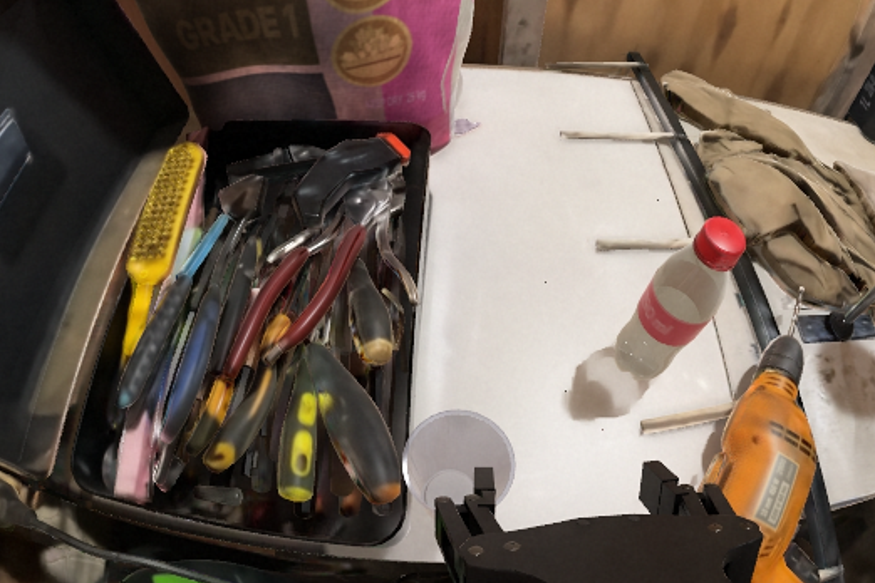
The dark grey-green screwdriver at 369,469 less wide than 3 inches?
yes
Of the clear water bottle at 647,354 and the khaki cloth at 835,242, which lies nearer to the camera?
the clear water bottle
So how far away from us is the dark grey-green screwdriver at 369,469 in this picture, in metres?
~0.24 metres
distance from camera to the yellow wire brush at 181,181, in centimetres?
~37 centimetres
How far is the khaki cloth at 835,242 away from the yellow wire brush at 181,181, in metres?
~0.65 metres
